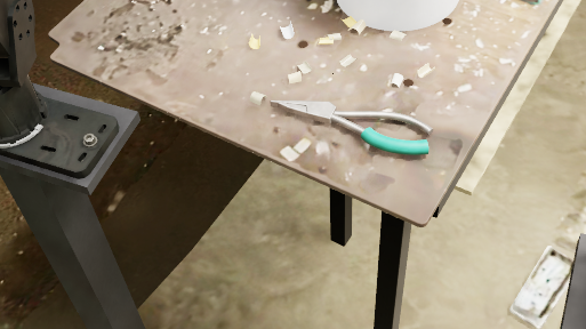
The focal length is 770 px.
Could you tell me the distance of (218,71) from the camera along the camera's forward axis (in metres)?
0.76

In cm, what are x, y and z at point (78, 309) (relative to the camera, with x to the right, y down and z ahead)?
(-27.9, 18.8, 98.2)

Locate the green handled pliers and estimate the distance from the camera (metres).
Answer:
[390, 144], 0.675 metres

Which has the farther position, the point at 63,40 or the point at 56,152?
the point at 63,40

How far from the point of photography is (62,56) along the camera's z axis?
2.582 ft

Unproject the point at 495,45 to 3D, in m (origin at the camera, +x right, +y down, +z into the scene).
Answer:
(0.198, -0.117, 0.763)

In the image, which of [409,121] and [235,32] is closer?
[409,121]

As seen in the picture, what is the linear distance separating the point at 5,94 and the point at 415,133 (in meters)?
0.36

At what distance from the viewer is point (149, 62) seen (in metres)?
0.78

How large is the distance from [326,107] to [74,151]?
0.23m

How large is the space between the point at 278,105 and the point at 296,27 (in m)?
0.12

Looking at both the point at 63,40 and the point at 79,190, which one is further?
the point at 63,40

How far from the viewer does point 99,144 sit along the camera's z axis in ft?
2.23

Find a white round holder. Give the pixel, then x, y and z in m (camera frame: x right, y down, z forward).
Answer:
(374, 0), at (0.080, -0.161, 0.758)

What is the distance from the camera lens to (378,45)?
30.39 inches

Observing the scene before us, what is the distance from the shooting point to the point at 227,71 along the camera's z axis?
760 mm

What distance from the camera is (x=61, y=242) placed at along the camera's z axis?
836 millimetres

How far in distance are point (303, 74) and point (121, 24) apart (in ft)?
0.70

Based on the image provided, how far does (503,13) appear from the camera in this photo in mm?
791
